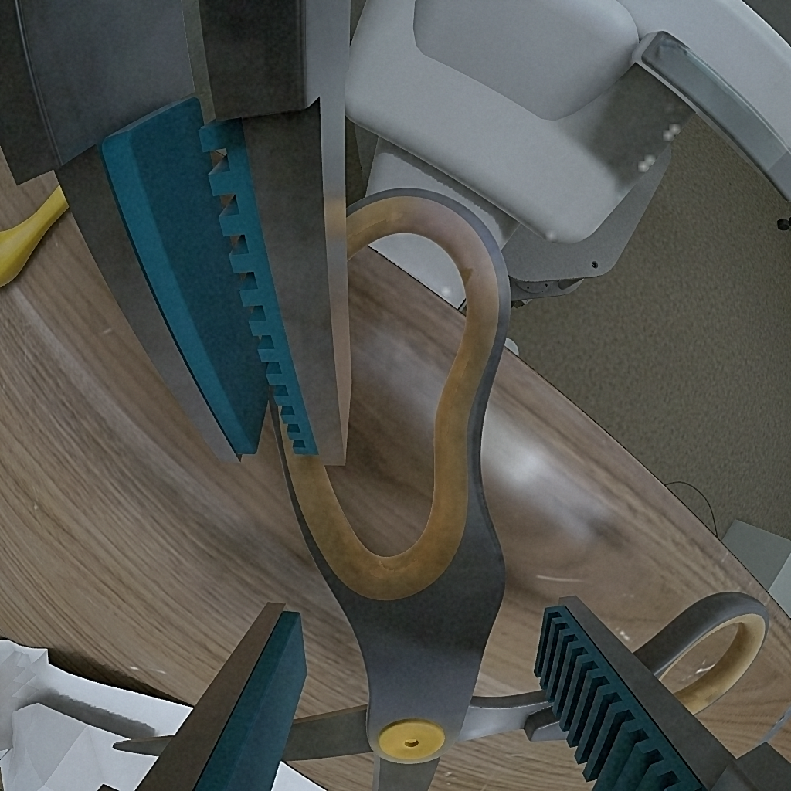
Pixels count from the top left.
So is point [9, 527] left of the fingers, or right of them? left
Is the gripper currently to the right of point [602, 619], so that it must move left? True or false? false
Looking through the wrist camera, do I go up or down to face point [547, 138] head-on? up
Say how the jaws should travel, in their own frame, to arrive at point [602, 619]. right 84 mm / down 51 mm / forward 75 mm
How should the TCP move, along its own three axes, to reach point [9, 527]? left 213 mm / down 25 mm / forward 74 mm
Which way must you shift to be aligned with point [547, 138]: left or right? right
